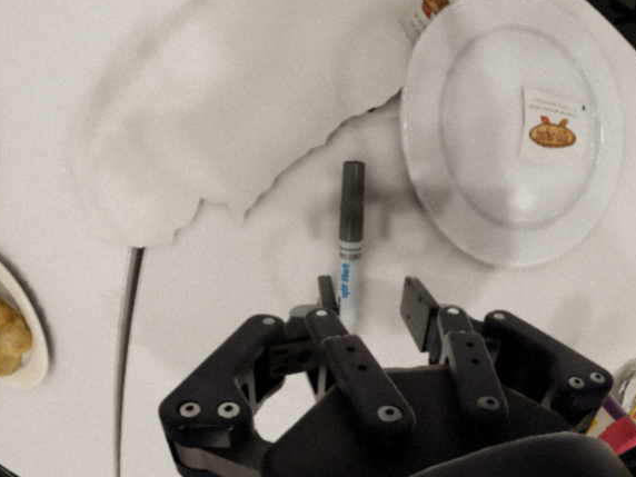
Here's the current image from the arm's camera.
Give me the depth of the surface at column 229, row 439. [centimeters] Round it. It's about 7cm away.
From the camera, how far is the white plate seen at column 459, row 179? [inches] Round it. It's roughly 8in from the lens.
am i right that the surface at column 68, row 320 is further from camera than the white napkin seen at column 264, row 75 yes
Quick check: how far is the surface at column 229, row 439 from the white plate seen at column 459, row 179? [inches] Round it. Around 8in, point to point.
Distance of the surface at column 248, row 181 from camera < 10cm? no
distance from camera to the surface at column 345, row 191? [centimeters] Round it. The depth is 20cm.
